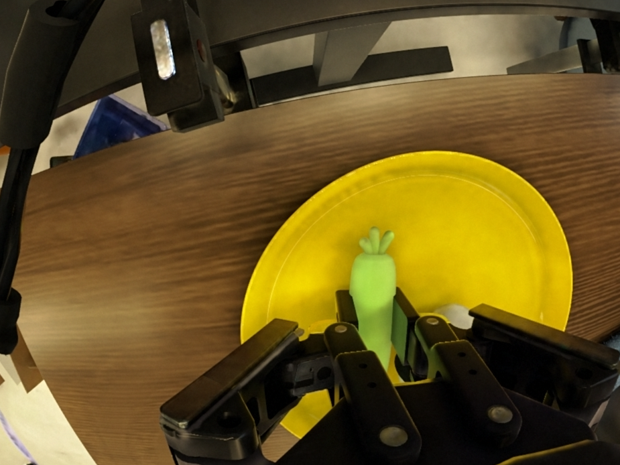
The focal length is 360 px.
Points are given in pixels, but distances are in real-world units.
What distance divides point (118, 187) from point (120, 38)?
7.8 cm

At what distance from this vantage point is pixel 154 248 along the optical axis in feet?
0.574

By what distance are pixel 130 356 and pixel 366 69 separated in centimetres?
77.1

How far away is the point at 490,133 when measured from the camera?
0.164 m

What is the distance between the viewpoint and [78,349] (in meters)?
0.191

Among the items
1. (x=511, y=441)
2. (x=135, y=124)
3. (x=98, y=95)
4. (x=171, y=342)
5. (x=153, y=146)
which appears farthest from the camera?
(x=135, y=124)

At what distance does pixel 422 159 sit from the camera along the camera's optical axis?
0.150 meters

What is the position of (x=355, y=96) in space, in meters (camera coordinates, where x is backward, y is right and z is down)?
(-0.159, 0.022, -0.064)

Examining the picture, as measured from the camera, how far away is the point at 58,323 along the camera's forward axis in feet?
0.611

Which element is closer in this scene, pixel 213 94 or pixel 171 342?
pixel 213 94

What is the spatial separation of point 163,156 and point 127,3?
0.251ft

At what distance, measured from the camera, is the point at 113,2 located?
0.378 ft

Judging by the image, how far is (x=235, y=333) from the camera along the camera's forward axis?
187 mm

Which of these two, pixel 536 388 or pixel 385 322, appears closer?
pixel 536 388

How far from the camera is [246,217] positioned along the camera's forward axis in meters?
0.172

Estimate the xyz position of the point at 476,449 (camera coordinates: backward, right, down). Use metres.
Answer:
(-0.063, 0.037, 0.048)

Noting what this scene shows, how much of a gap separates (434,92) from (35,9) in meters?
0.163

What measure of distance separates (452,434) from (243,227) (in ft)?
0.434

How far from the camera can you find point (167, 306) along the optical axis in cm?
18.3

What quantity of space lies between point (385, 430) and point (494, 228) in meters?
0.139

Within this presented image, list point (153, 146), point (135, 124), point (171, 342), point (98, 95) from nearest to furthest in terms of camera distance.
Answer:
point (98, 95)
point (153, 146)
point (171, 342)
point (135, 124)

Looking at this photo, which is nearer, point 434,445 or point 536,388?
point 434,445

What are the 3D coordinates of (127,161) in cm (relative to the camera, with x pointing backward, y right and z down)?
(-16.4, -9.3, -3.6)
